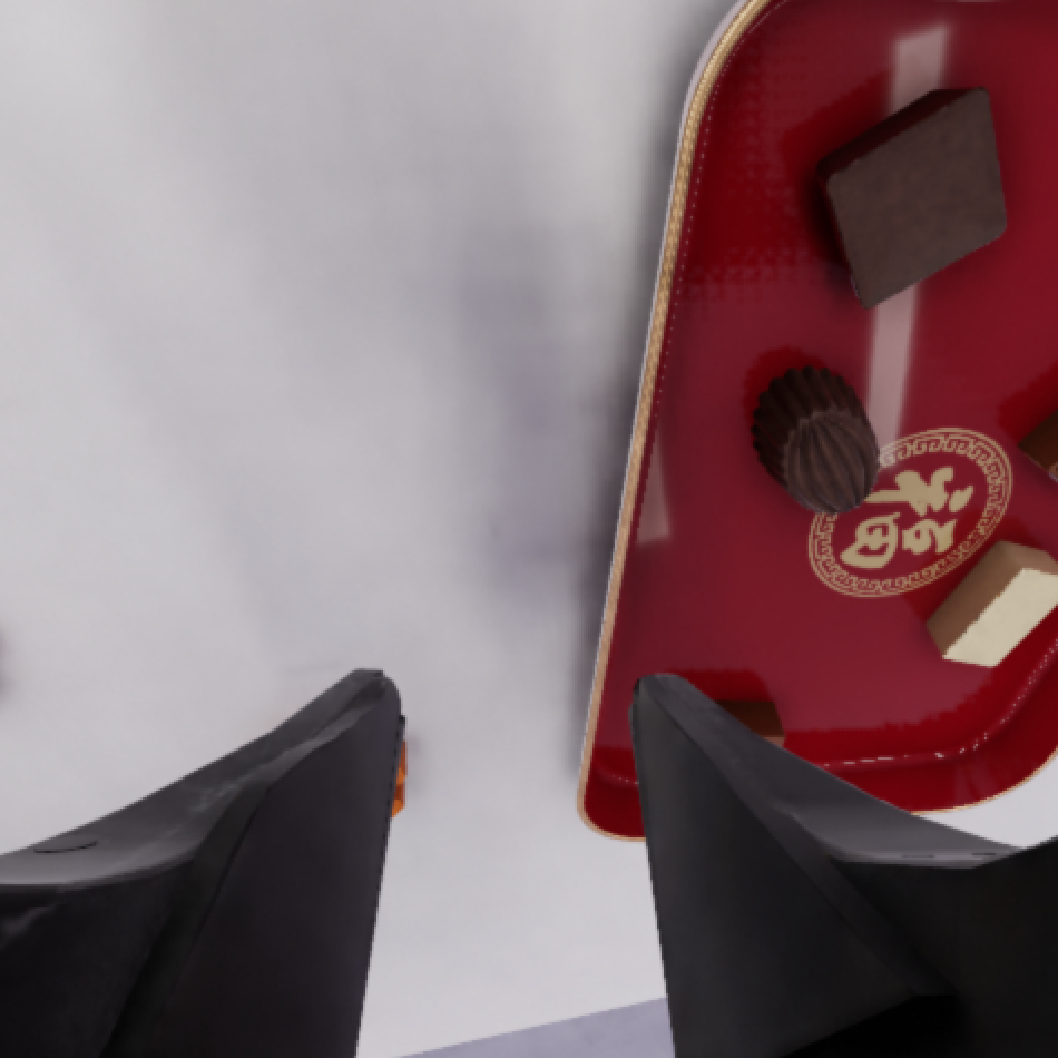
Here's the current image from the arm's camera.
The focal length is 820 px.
Report the depth value at the dark ridged chocolate near [811, 439]. -> 176 millimetres.
Planning a pinch grasp on the dark ridged chocolate near [811, 439]: how wide is it? -> 33 millimetres.
which is nearer, the dark chocolate near [909, 179] or the white chocolate near [1019, 582] -> The dark chocolate.
